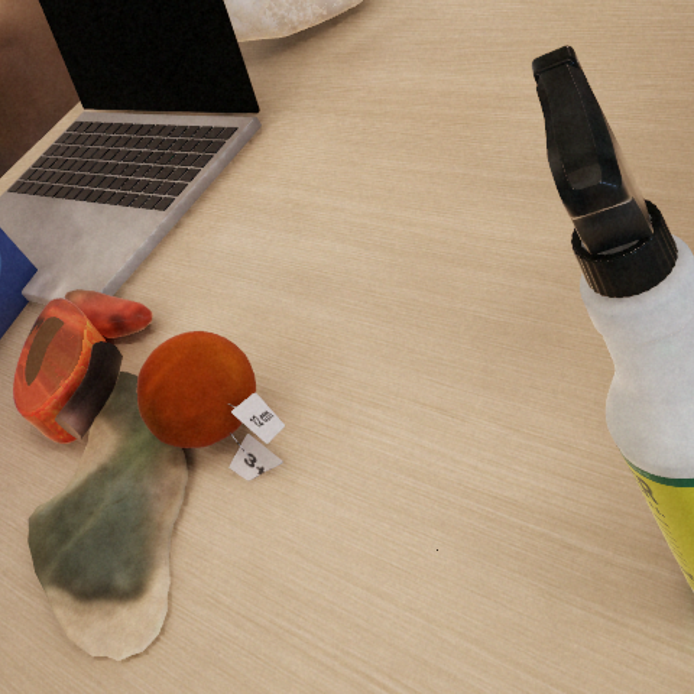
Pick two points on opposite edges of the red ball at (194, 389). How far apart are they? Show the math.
Physical size: about 9.8 cm
Edges: (167, 339), (244, 478)
Apparent size = sqrt((244 - 167)^2 + (478 - 339)^2) = 159 px
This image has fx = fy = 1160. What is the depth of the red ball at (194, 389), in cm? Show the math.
Depth = focal length * physical size / apparent size = 1160 * 9.8 / 159 = 71.5 cm
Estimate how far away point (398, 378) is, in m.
0.697
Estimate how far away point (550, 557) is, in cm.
55.8
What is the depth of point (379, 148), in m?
0.888
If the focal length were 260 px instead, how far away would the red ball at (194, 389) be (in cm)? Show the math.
Depth = focal length * physical size / apparent size = 260 * 9.8 / 159 = 16.0 cm
